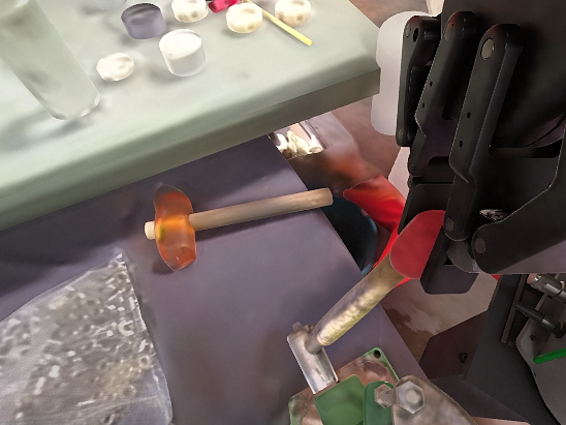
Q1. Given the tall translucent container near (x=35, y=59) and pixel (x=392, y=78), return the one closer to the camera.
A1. tall translucent container near (x=35, y=59)

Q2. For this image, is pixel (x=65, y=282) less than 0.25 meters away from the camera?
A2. No

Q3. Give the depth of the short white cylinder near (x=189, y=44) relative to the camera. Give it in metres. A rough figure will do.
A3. 0.45

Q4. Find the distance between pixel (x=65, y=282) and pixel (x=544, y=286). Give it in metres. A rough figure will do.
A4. 0.67

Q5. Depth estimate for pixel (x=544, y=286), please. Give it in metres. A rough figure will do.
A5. 0.39

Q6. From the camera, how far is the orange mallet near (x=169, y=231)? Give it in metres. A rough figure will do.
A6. 0.48

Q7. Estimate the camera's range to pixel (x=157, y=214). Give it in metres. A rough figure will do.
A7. 0.51

